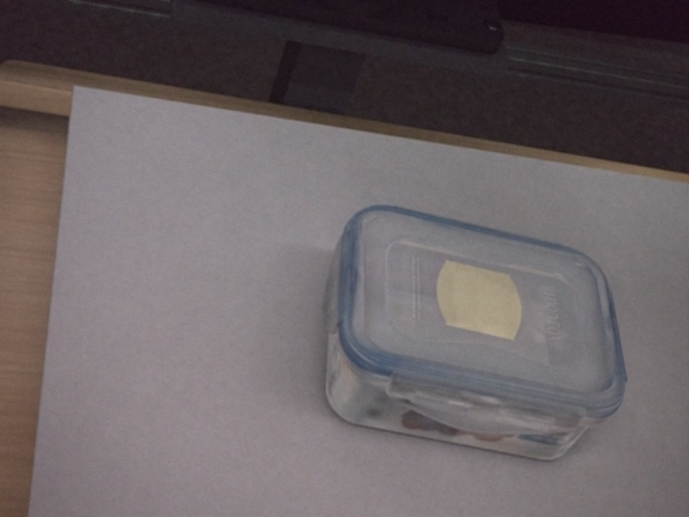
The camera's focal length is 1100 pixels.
Camera distance of point (493, 258), in mm? Answer: 486 millimeters
From the camera's viewpoint, is point (472, 134) closer in than point (506, 372)? Write 1 for yes and 0 for no. Answer: 0
How far does the camera sit from point (412, 16), in mm? Answer: 667 millimeters
Which is the far one, point (68, 63) or point (609, 314)? Answer: point (68, 63)
